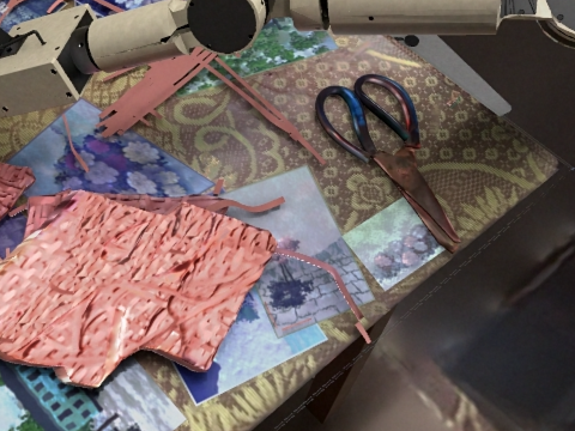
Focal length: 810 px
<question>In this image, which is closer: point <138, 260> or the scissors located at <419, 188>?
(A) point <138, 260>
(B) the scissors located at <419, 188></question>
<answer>(A) point <138, 260></answer>
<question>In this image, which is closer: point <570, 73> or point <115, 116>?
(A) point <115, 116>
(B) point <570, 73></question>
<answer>(A) point <115, 116></answer>
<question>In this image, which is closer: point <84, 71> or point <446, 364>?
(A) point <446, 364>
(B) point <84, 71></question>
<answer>(B) point <84, 71></answer>
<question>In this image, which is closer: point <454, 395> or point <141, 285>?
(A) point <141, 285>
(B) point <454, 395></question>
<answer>(A) point <141, 285></answer>
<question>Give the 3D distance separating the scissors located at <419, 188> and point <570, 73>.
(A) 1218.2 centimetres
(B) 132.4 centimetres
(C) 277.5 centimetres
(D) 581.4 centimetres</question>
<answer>(B) 132.4 centimetres</answer>
